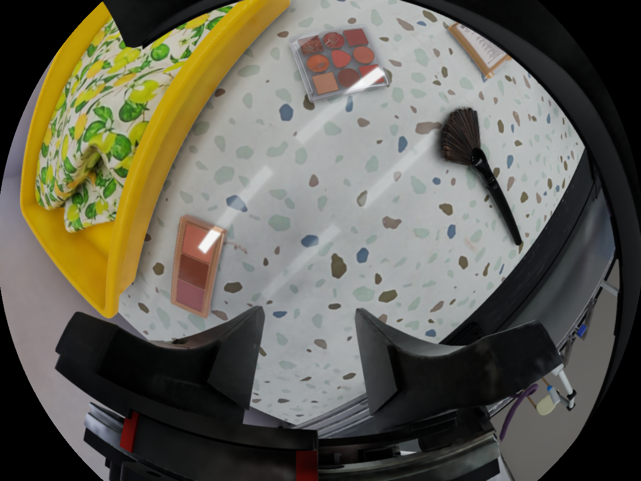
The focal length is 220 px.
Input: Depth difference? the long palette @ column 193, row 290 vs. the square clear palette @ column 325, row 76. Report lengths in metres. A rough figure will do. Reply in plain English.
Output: The depth of the long palette @ column 193, row 290 minus the depth of the square clear palette @ column 325, row 76 comes out to 0.05 meters.
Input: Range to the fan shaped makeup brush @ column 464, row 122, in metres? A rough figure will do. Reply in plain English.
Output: The fan shaped makeup brush @ column 464, row 122 has a depth from the camera of 0.16 meters.
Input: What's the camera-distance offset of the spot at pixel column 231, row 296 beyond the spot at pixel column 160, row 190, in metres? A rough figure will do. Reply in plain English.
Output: Measured from the camera, the spot at pixel column 231, row 296 sits behind the spot at pixel column 160, row 190 by 0.04 meters.
